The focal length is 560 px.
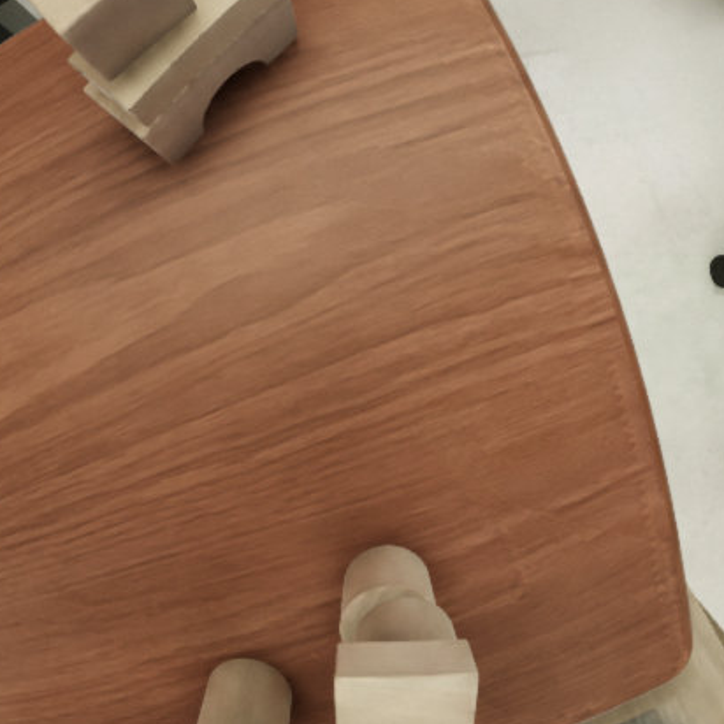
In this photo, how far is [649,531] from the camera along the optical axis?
17.4cm

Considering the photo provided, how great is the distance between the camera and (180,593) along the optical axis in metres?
0.18

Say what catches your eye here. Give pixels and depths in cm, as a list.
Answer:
- wooden cylinder (398, 566): 15.7 cm
- wooden arch block (246, 44): 14.4 cm

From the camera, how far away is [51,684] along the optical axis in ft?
0.59

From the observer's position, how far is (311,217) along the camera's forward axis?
0.17 m

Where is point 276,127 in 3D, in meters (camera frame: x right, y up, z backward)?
(-0.027, 0.076, -0.167)

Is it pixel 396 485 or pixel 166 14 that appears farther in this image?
pixel 396 485

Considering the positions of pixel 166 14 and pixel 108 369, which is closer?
pixel 166 14

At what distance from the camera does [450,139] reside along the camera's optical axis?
0.17 meters

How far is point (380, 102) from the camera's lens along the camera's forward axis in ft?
0.55

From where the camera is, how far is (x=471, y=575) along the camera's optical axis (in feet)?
0.57

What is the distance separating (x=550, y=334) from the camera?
17.1cm

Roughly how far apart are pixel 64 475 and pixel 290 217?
118 mm

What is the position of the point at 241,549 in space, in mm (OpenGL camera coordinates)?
(-40, -62, -175)

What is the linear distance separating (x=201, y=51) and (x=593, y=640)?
0.759 feet

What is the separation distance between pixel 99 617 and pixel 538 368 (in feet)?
0.59

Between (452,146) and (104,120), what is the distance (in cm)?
11.9

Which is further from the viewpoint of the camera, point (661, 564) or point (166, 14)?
point (661, 564)
